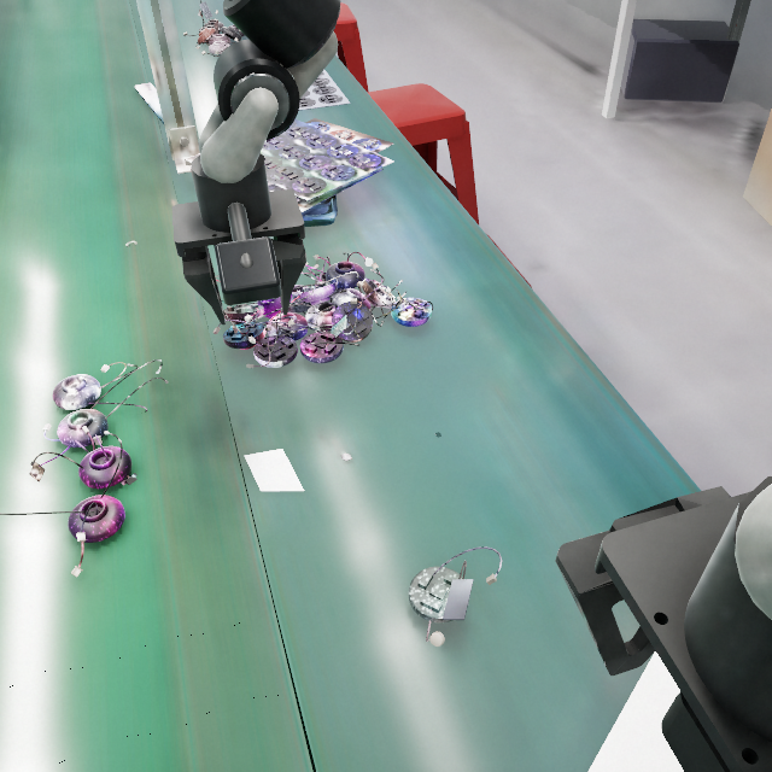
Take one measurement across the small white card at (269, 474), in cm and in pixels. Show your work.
Real size: about 3.1 cm
Endpoints: (256, 481), (290, 465)
Size in pixels = sqrt((290 - 256)^2 + (481 - 465)^2) = 38 px
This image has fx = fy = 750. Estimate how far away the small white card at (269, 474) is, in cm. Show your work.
Distance from the camera = focal length * real size / size in pixels = 750 * 3.1 / 38 = 61.2 cm
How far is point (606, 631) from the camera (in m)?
0.279
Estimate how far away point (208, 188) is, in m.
0.567
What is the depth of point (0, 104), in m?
1.254
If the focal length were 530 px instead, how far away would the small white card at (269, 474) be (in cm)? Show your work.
Distance from the camera = focal length * real size / size in pixels = 530 * 3.1 / 38 = 43.2 cm
